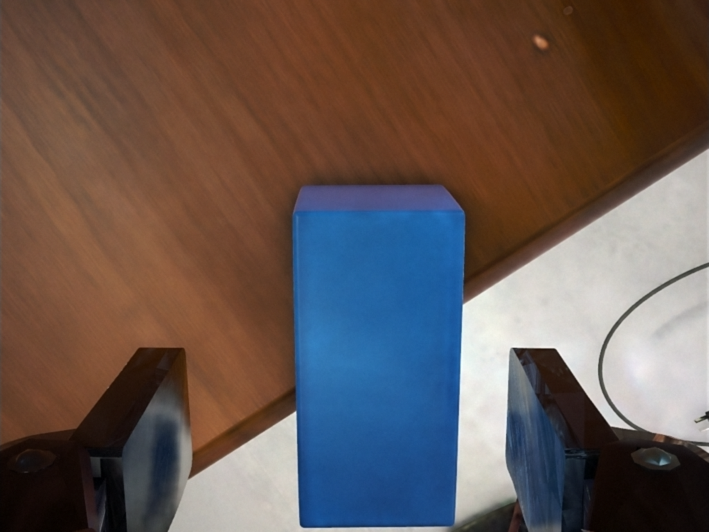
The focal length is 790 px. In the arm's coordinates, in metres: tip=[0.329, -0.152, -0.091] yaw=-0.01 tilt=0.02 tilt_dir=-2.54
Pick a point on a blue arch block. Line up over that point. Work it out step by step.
Blue arch block: pixel (358, 325)
Going straight down, the gripper lands at: (350, 381)
Error right in the image ≈ 0.002 m
Error up in the image ≈ 0.011 m
Image right, in the arm's axes = (cos(yaw), sin(yaw)) = (cos(-0.01), sin(-0.01)) = (1.000, -0.010)
Image up, in the arm's axes = (-sin(yaw), cos(yaw)) = (0.010, 1.000)
Move = error right · image right + error up · image up = 0.002 · (1.000, -0.010) + 0.011 · (0.010, 1.000) = (0.002, 0.011) m
New position = tip + move = (0.329, -0.152) + (0.002, 0.011) = (0.331, -0.141) m
Distance to move = √(0.002² + 0.011²) = 0.011 m
Lined up before moving (within 0.02 m)? 0.011 < 0.02, so yes
